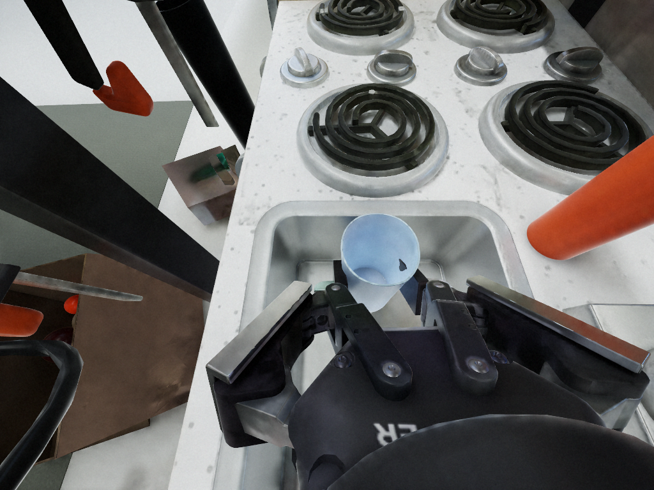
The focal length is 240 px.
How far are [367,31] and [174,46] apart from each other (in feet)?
0.679

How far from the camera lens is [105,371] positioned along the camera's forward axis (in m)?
0.483

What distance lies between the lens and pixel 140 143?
1021 millimetres

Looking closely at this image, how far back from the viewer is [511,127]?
20.0 cm

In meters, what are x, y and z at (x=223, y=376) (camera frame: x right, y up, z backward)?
(-0.030, -0.038, -0.069)

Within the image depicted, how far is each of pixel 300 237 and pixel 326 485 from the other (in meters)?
0.167

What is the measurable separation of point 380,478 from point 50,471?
0.966 meters

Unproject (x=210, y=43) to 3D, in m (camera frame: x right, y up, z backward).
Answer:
(-0.294, 0.510, -0.602)

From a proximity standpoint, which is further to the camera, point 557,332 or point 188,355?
point 188,355

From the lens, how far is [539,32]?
0.268 m

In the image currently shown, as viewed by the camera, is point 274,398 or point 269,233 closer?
point 274,398

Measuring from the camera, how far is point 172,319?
2.057 ft

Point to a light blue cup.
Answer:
[376, 237]

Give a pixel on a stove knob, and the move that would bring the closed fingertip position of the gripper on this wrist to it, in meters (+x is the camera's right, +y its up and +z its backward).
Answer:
[303,66], offset (-0.055, 0.200, -0.075)

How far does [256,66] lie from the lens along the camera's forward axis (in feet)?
4.132

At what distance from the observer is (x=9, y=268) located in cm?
10.9

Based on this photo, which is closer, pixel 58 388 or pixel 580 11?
pixel 58 388

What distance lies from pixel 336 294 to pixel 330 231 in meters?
0.091

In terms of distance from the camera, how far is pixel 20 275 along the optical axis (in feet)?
0.407
